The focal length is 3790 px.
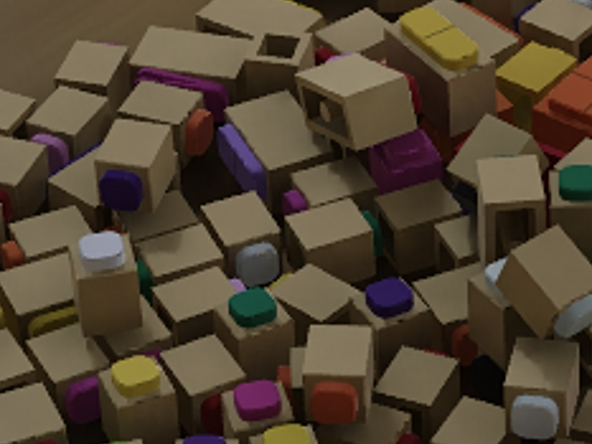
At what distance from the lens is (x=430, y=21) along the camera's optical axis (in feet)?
1.706

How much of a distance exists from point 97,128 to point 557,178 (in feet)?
0.243

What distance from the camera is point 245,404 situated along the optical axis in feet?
1.546

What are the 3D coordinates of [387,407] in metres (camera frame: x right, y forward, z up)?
(0.011, 0.476, -0.023)

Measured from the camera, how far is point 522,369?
0.467 meters

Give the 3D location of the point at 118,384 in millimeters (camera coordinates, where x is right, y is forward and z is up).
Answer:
(-22, 476, -20)

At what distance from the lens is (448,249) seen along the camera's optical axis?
50.1cm

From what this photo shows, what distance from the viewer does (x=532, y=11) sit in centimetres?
54.2

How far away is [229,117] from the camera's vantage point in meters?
0.525

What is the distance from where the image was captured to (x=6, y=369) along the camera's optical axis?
485 mm

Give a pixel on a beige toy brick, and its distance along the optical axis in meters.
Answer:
(146, 409), 0.477 meters

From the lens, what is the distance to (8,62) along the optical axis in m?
0.553

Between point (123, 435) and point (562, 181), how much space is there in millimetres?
65
